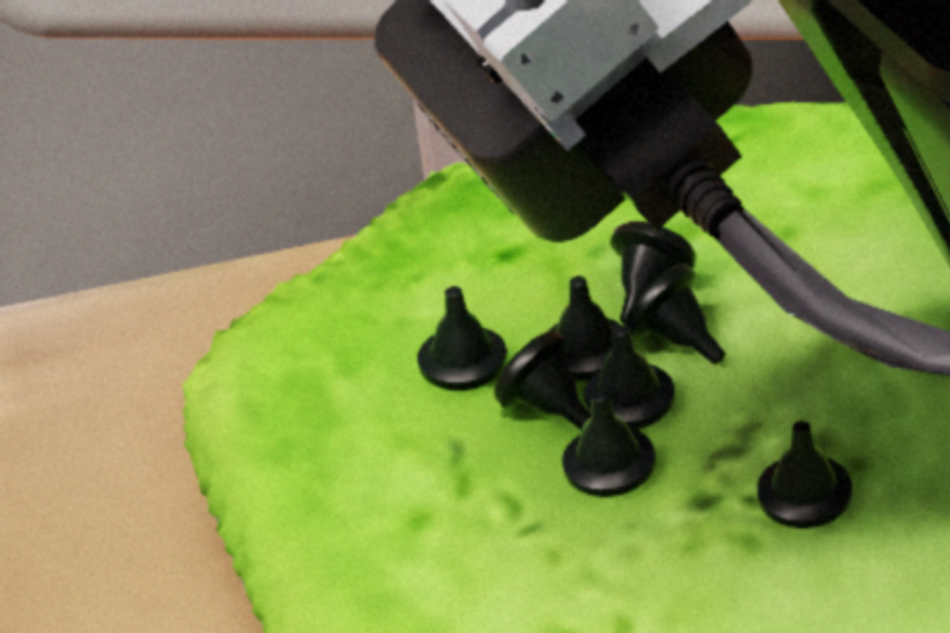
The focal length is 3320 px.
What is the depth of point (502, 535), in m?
0.550
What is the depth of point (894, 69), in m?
0.497
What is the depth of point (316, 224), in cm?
176.2
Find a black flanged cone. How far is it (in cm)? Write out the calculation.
Pixel: (454, 347)
Edges: (421, 375), (482, 324)
Apparent size = sqrt((482 - 421)^2 + (375 - 324)^2) = 80 px
True size ≈ 1.4 cm
Depth = focal length * true size / apparent size = 3320 * 1.4 / 80 = 58.1 cm
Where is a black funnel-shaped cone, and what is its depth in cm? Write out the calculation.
Pixel: (794, 487)
Edges: (769, 517), (829, 457)
Apparent size = sqrt((829 - 769)^2 + (517 - 457)^2) = 85 px
True size ≈ 1.4 cm
Depth = focal length * true size / apparent size = 3320 * 1.4 / 85 = 54.7 cm
